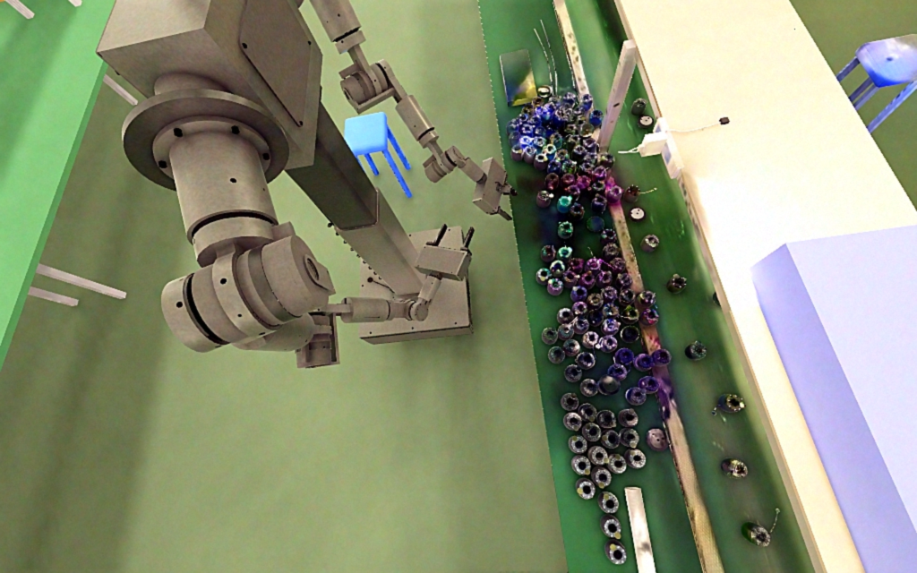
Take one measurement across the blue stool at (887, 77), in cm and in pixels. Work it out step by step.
Real span ≈ 34.2 cm
Edge pixels: (858, 48), (907, 98)
Apparent span = √((907 - 858)² + (98 - 48)²) = 70 px
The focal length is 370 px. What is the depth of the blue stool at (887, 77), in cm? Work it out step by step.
Distance from the camera = focal length × real span / apparent span = 370 × 34.2 / 70 = 180.8 cm
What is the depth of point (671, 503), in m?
1.054
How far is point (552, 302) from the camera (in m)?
1.307
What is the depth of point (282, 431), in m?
2.060
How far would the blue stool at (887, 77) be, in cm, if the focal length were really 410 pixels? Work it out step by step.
Distance from the camera = focal length × real span / apparent span = 410 × 34.2 / 70 = 200.3 cm
